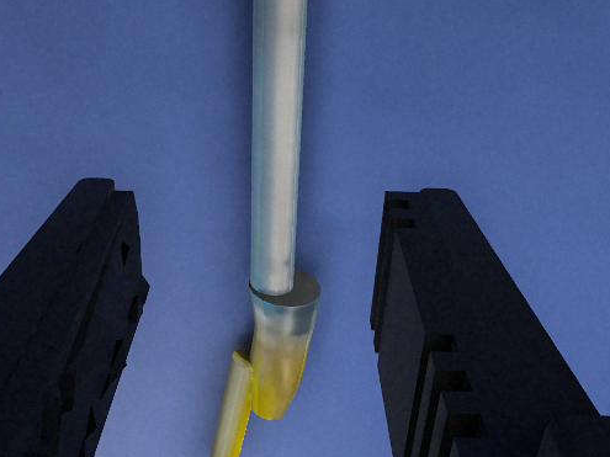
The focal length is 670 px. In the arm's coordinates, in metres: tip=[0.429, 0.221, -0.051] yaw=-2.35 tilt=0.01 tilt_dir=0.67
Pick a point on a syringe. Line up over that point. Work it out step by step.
Syringe: at (287, 288)
Going straight down, the gripper lands at: (271, 177)
Offset right in the image ≈ 0.003 m
Offset up in the image ≈ -0.018 m
Image right, in the arm's axes = (cos(yaw), sin(yaw)) = (cos(-2.35), sin(-2.35)) = (-0.703, -0.711)
Image up, in the arm's axes = (-sin(yaw), cos(yaw)) = (0.711, -0.703)
Move = offset right · image right + offset up · image up = 0.003 · (-0.703, -0.711) + (-0.018) · (0.711, -0.703) = (-0.015, 0.011) m
New position = tip + move = (0.429, 0.221) + (-0.015, 0.011) = (0.414, 0.232) m
Distance to move = √((-0.015)² + 0.011²) = 0.019 m
Lined up before moving (within 0.02 m)? 0.019 < 0.02, so yes
